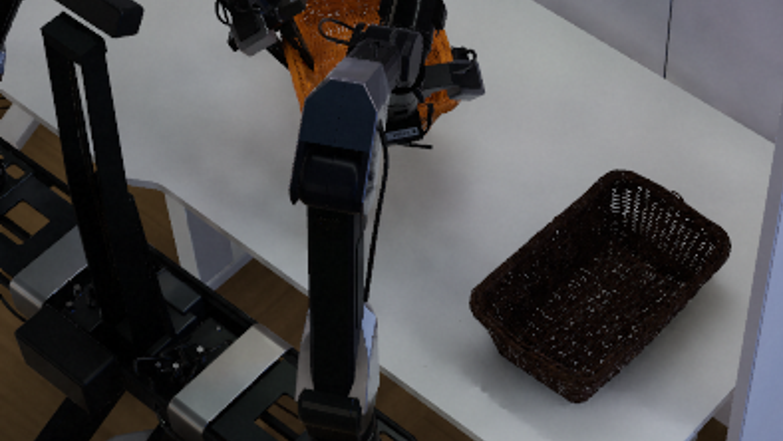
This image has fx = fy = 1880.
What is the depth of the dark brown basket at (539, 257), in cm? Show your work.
Actual span ≈ 29.3 cm
Edges: (510, 362), (686, 202)
Span in pixels = √((686 - 510)² + (362 - 202)²) = 238 px
Depth = focal length × actual span / span in pixels = 1880 × 29.3 / 238 = 231.4 cm
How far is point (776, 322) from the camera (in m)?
2.06
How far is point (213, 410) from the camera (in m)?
2.24
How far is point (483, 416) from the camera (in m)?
2.24
